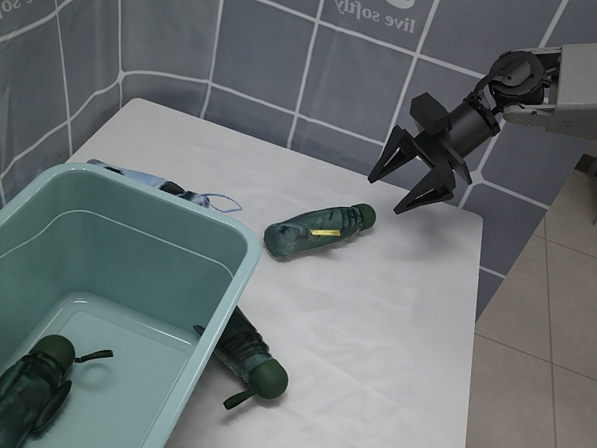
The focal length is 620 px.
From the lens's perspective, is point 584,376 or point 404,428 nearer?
point 404,428

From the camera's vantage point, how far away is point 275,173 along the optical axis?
0.971 meters

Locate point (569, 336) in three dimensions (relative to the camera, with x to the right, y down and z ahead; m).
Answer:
(0.849, 0.352, 1.956)

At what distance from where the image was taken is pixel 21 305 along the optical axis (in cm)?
60.8

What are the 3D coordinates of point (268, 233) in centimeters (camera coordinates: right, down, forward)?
(-3.9, 1.3, 82.1)

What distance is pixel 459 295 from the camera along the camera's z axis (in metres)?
0.868

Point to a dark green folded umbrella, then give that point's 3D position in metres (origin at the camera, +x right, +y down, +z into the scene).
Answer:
(20, 398), at (-0.249, 0.156, 0.558)

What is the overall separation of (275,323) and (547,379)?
52.34 inches

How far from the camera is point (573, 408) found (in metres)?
1.745

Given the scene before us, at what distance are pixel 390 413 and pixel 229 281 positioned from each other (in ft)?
0.800

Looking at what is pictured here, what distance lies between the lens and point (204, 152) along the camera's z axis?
38.01 inches

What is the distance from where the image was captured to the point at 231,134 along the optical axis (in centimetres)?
101.6

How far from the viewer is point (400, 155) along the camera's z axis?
83.9cm

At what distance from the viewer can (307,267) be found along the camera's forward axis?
32.89 inches

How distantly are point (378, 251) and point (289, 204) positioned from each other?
14.9 centimetres

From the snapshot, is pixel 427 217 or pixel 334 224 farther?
pixel 427 217

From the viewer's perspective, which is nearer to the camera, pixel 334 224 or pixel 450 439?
pixel 450 439

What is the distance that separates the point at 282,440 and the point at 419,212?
46.8 centimetres
